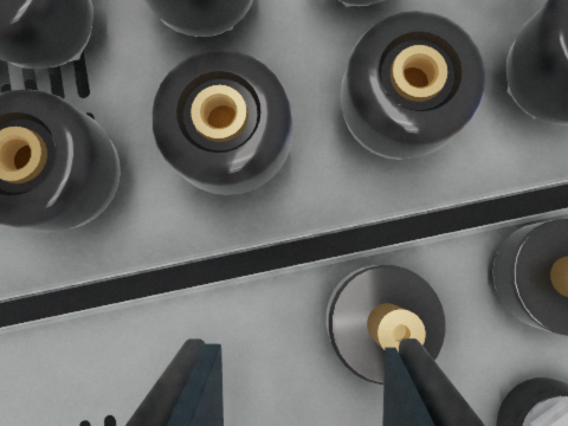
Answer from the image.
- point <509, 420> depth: 124 mm
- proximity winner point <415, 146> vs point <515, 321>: Point <415, 146>
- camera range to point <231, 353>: 134 mm
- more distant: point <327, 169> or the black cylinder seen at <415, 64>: Point <327, 169>
